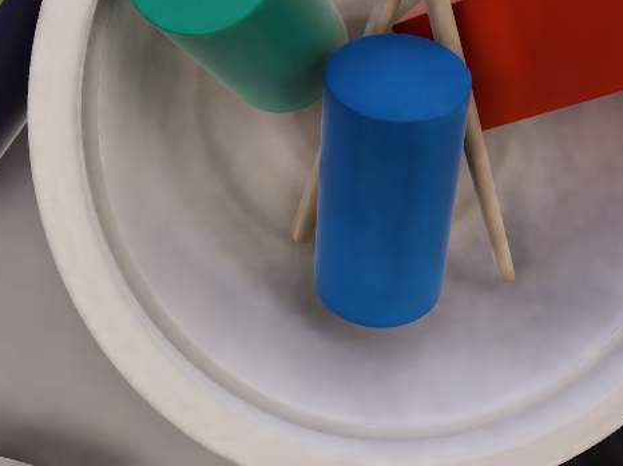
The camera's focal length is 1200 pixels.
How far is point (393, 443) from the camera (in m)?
0.245
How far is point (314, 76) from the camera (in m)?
0.250
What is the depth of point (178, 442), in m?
0.285
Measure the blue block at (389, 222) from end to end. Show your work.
Real size ≈ 6.5 cm
Opposite edges: (383, 328), (400, 33)
Size in pixels = √((400 − 383)² + (328 − 33)²) = 295 px
